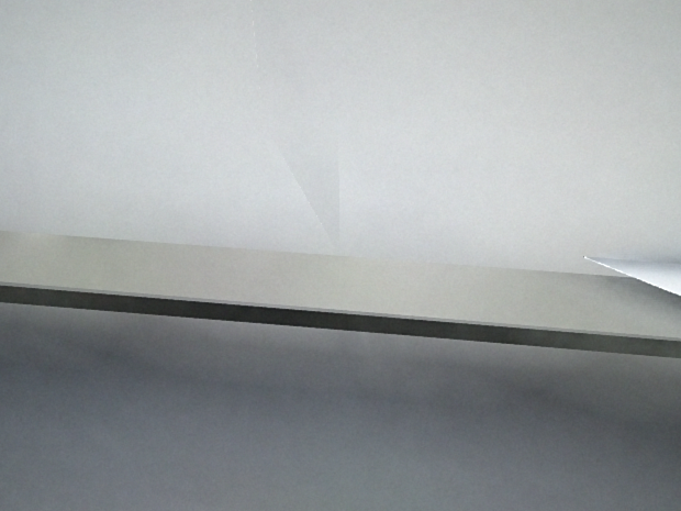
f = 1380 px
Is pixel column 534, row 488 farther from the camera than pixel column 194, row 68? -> yes
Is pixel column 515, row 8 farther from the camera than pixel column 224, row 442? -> no
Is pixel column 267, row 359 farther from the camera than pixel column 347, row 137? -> yes
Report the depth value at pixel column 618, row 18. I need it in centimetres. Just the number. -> 18.8
